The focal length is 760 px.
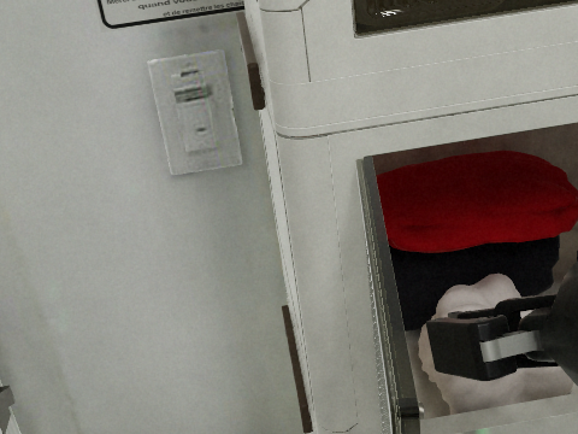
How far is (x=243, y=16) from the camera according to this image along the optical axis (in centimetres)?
55.9

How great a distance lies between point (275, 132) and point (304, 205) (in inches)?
1.65

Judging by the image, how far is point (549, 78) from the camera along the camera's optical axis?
0.39 metres

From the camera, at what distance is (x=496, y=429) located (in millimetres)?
497

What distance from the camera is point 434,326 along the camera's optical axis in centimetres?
39.3

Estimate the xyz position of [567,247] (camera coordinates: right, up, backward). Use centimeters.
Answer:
(26.7, -2.9, -73.3)

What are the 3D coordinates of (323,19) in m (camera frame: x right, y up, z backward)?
(0.016, 0.093, -0.361)

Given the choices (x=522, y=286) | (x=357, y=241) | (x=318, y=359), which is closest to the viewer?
(x=357, y=241)

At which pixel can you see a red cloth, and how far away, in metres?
(529, 186), 0.592 metres

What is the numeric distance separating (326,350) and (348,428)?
0.210ft

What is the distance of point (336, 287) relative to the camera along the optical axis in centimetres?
43.2

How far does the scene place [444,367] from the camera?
15.31 inches

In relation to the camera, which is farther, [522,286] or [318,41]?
[522,286]

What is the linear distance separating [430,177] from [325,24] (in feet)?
0.90

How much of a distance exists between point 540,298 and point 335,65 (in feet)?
0.50

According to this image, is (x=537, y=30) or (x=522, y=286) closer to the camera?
(x=537, y=30)

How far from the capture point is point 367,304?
43.9 cm

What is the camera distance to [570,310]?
325 millimetres
